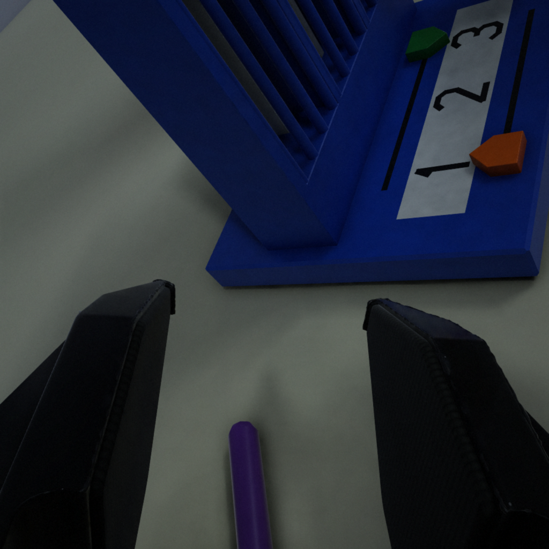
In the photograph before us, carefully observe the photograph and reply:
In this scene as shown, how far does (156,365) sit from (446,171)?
0.410 feet

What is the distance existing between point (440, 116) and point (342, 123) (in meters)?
0.031

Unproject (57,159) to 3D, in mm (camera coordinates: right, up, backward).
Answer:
(-128, 68, -377)

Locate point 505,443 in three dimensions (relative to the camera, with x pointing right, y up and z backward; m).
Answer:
(0.022, -0.016, -0.060)

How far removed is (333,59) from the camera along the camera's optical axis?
0.195 m

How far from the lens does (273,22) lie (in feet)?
0.577

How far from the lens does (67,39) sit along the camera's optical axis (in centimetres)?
51.3

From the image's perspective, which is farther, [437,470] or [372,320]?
[372,320]

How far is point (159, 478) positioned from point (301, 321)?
0.207ft

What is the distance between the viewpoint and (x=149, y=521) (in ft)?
0.601

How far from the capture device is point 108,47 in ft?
0.496

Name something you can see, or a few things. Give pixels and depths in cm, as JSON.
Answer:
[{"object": "dowel", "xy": [252, 473], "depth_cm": 16.6}]

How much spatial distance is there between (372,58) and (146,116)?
0.170 m

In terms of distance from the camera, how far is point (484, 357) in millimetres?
72

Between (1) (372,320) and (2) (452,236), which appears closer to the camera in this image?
(1) (372,320)

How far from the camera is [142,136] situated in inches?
13.17

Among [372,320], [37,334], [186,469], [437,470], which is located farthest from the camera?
[37,334]

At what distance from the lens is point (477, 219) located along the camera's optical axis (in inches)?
6.61
